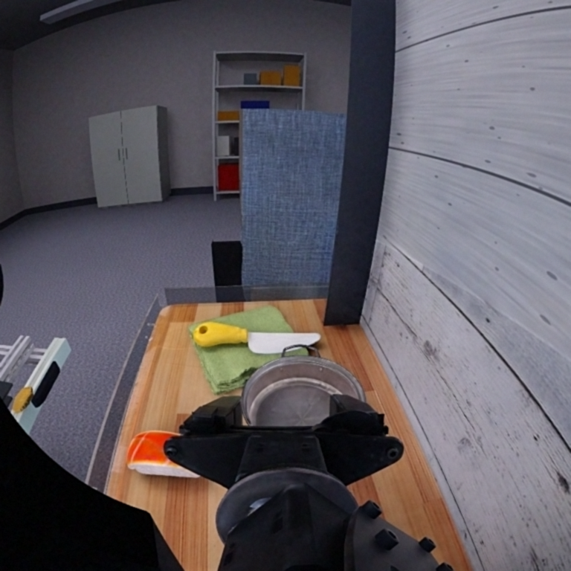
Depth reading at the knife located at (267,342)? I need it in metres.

0.297 m.

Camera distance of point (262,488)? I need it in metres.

0.062 m.

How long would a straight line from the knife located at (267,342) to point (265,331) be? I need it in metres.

0.026 m.

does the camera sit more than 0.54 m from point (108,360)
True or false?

True.

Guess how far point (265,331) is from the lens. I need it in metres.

0.321 m.

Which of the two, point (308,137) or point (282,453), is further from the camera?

Point (308,137).

